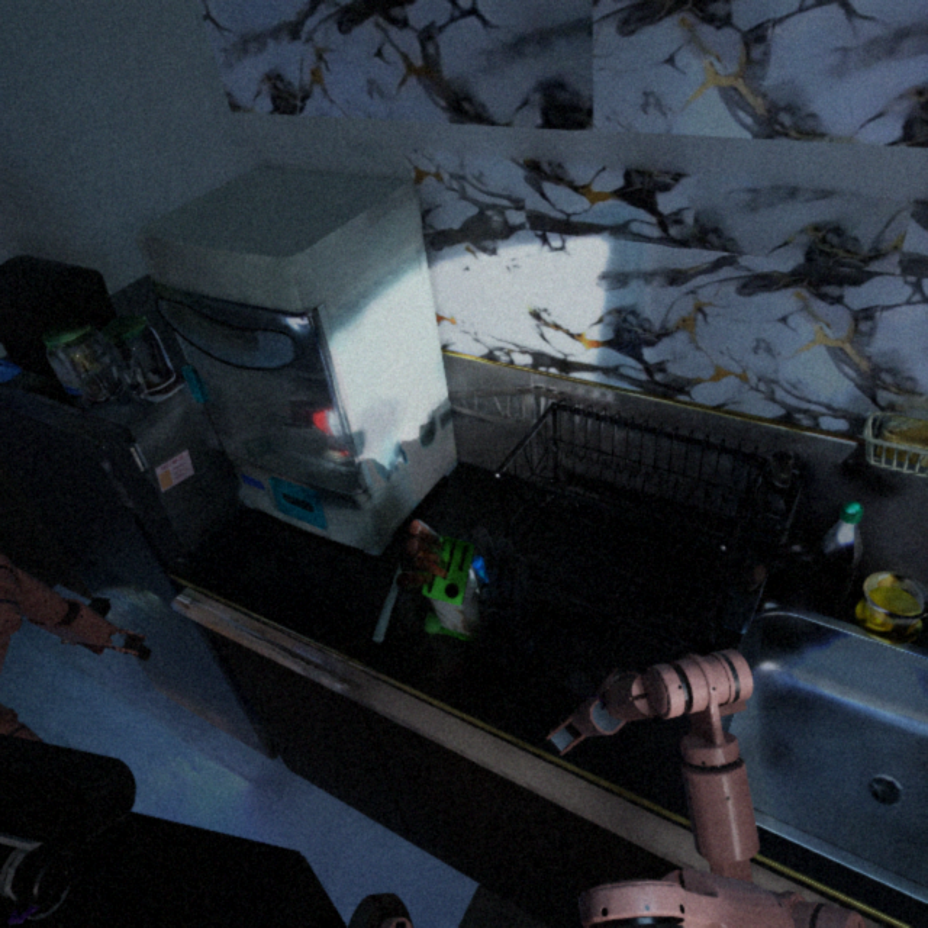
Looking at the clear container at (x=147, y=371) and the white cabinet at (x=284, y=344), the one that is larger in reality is the white cabinet.
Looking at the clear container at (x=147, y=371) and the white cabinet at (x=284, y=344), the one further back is the clear container.
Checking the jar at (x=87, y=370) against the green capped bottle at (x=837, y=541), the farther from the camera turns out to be the jar.
